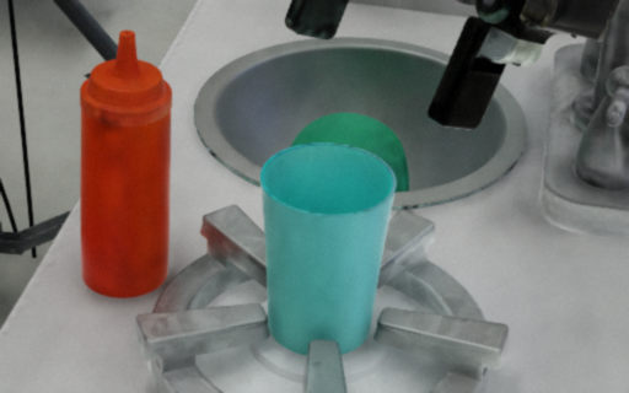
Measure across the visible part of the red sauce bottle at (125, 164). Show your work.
True span ≈ 3.5 cm
Edge pixels: (81, 164), (170, 164)
Apparent span = 170 − 81 = 89 px
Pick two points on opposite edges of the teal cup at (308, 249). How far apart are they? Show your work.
True span ≈ 4.3 cm
Edge pixels: (265, 249), (382, 249)
Apparent span = 382 − 265 = 117 px
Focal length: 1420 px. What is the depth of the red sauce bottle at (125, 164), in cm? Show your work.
Depth = focal length × true span / apparent span = 1420 × 3.5 / 89 = 55.8 cm
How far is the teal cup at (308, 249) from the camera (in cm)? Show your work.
Depth = focal length × true span / apparent span = 1420 × 4.3 / 117 = 52.2 cm
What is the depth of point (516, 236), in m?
0.626
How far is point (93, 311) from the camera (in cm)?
56.8
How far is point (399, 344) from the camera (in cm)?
53.2
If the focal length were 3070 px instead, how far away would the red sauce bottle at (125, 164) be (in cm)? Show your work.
Depth = focal length × true span / apparent span = 3070 × 3.5 / 89 = 120.7 cm
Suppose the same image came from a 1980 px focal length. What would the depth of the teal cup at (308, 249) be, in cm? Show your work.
Depth = focal length × true span / apparent span = 1980 × 4.3 / 117 = 72.8 cm
